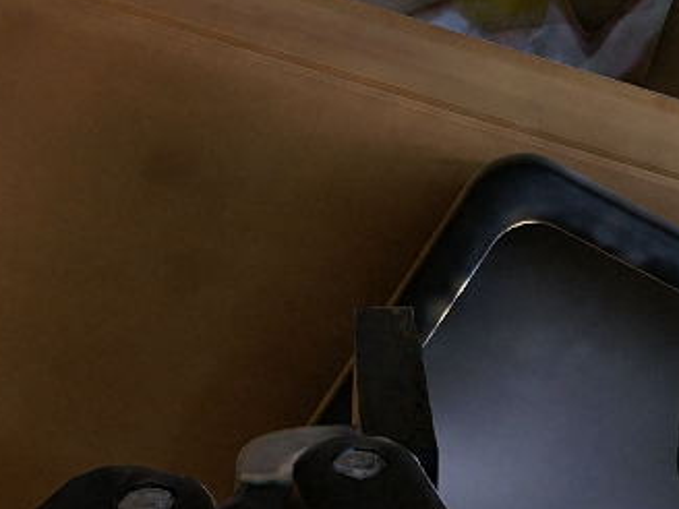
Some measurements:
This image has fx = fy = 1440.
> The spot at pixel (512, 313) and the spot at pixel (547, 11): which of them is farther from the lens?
spot at pixel (547, 11)
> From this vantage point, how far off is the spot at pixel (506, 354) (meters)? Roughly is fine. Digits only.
0.28
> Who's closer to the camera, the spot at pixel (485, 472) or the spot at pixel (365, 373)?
spot at pixel (365, 373)
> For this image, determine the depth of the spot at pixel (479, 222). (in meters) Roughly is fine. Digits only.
0.22
